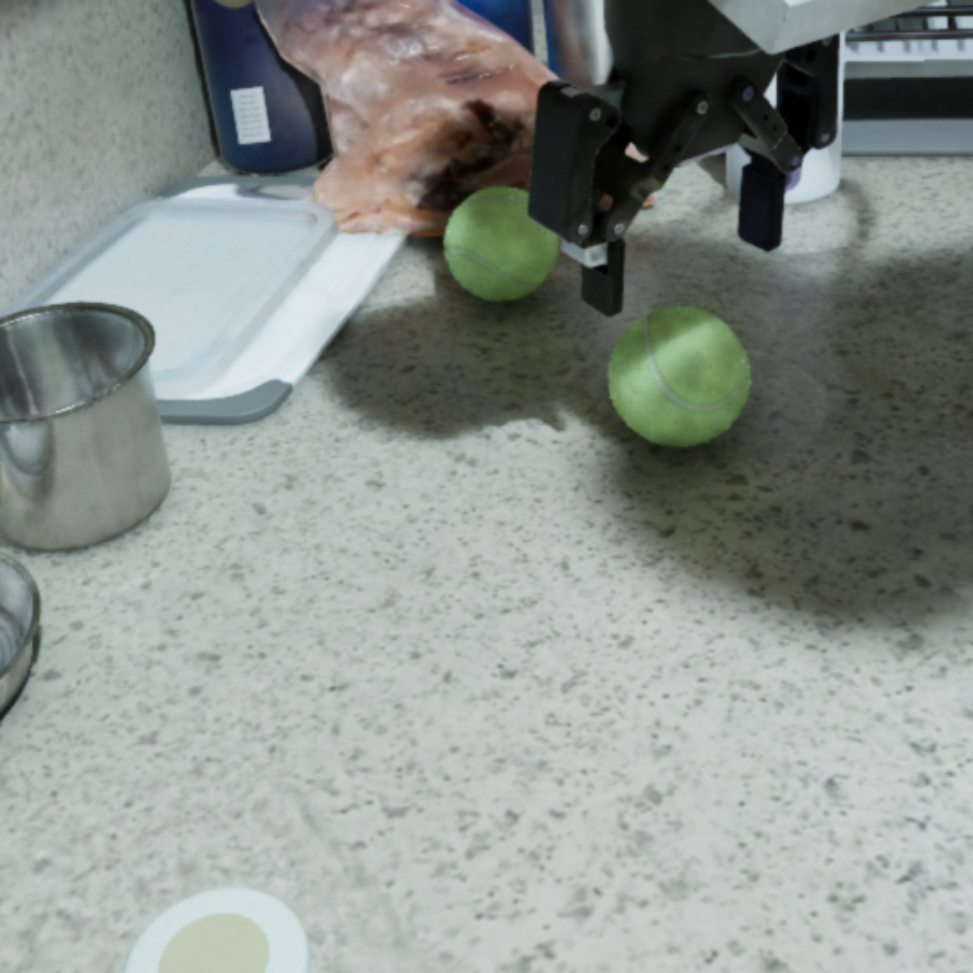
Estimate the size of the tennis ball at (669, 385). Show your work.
Real span ≈ 6.6 cm
Edge pixels: (629, 426), (729, 326)
Span in pixels = √((729 - 629)² + (426 - 326)²) = 141 px
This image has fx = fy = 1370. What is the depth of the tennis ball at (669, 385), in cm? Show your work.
Distance = focal length × real span / span in pixels = 1370 × 6.6 / 141 = 64.1 cm
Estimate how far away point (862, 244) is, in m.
0.82
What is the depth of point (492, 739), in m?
0.51
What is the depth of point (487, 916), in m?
0.44
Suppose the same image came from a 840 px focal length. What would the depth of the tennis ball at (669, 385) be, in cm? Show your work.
Distance = focal length × real span / span in pixels = 840 × 6.6 / 141 = 39.3 cm
